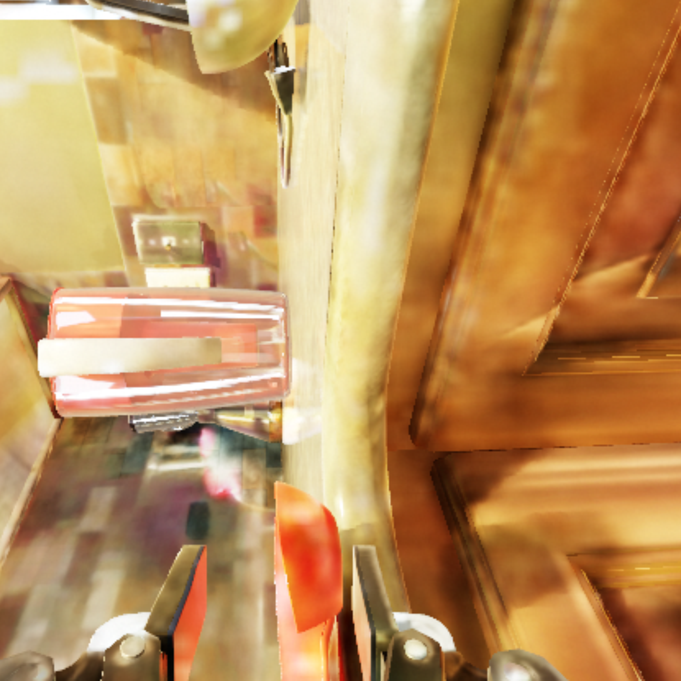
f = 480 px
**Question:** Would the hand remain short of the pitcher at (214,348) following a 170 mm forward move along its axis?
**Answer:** yes

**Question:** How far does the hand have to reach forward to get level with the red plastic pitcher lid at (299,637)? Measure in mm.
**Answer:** 27

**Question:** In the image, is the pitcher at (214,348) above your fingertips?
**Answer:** yes

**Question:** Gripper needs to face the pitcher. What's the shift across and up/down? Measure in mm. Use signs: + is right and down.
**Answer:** [-70, -28]

